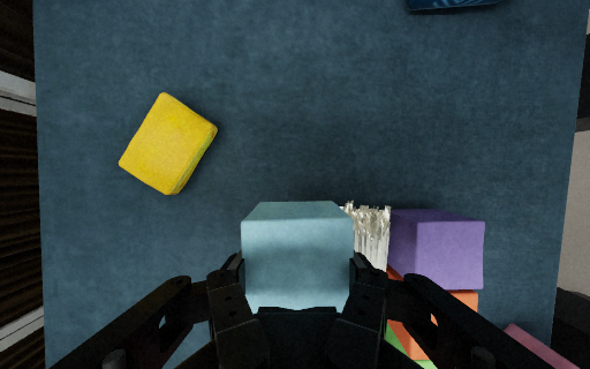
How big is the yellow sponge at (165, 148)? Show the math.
Real size: about 10.1 cm
Edges: (144, 183), (191, 109)
Size in pixels = sqrt((191 - 144)^2 + (183 - 109)^2) = 88 px
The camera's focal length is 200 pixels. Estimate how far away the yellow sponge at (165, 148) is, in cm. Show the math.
Depth = focal length * real size / size in pixels = 200 * 10.1 / 88 = 23.0 cm
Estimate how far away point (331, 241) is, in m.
0.121
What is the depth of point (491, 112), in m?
0.263
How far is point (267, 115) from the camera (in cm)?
25.8
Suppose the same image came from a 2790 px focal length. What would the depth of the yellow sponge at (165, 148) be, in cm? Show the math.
Depth = focal length * real size / size in pixels = 2790 * 10.1 / 88 = 320.2 cm
